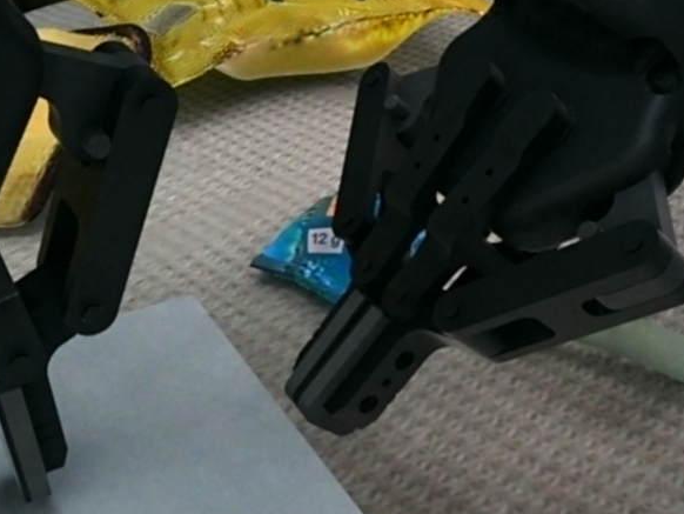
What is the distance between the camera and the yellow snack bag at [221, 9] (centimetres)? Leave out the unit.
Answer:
53.7
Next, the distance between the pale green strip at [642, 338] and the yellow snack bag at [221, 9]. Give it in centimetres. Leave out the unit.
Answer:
29.8
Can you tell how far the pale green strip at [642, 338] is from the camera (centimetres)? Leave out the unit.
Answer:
35.5
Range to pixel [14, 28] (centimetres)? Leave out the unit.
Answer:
17.7
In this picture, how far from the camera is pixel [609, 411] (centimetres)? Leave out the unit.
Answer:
33.8
